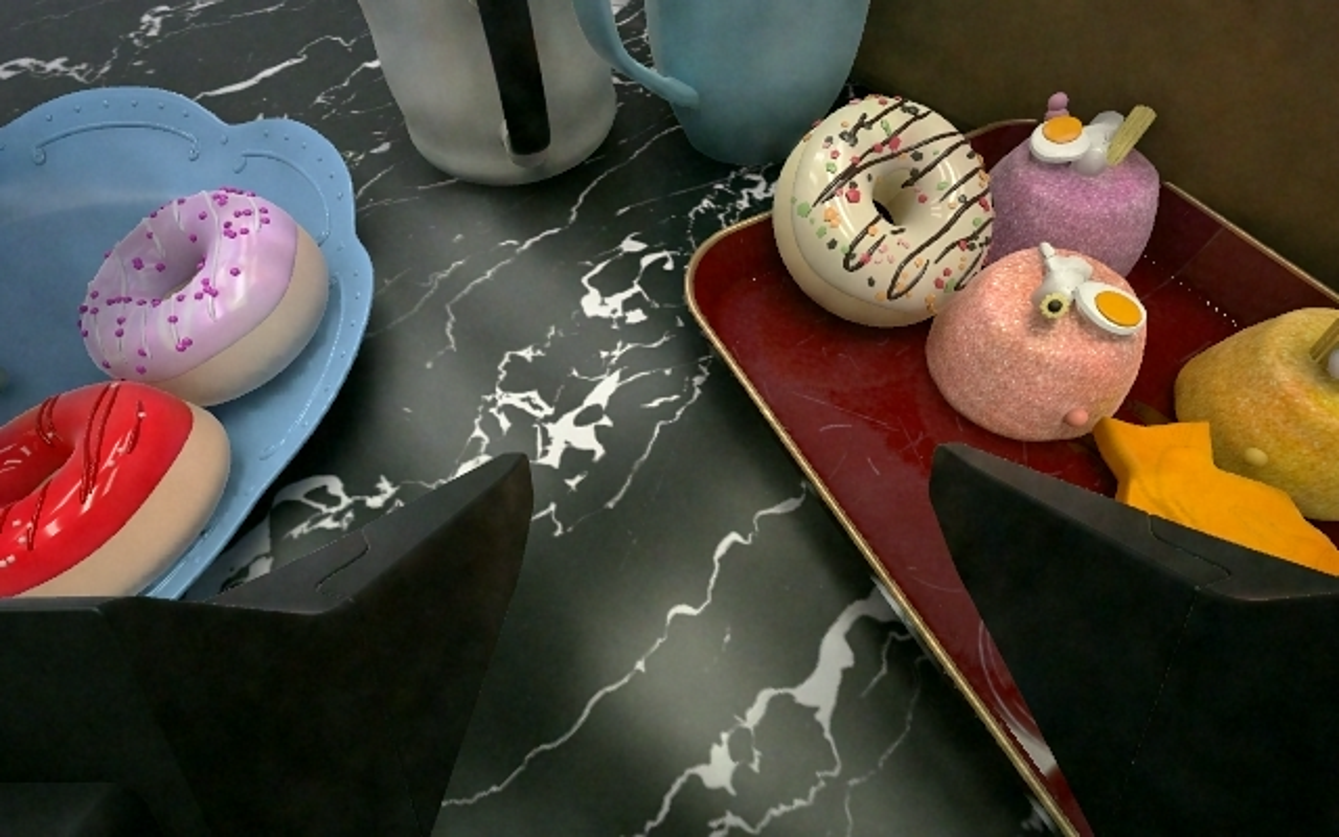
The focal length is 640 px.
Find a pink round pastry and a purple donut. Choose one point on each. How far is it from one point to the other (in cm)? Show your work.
Pink round pastry: at (1078, 348), depth ≈ 16.2 cm
Purple donut: at (262, 298), depth ≈ 17.6 cm
Offset across the image ≈ 21.6 cm
Depth offset = 17.6 - 16.2 = 1.4 cm
Total distance = √(offset across the image² + depth offset²) = √(21.6² + 1.4²) = 21.6 cm
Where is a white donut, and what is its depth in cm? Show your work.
Position in the image: (879, 254)
Edge pixels: (804, 290), (961, 134)
Size in the image = √((961 - 804)² + (290 - 134)²) = 221 px
Actual size ≈ 6.5 cm
Depth = focal length × actual size / size in the image = 640 × 6.5 / 221 = 18.8 cm
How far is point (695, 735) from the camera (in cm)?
15.0
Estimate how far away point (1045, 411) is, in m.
0.172
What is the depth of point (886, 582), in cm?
14.5
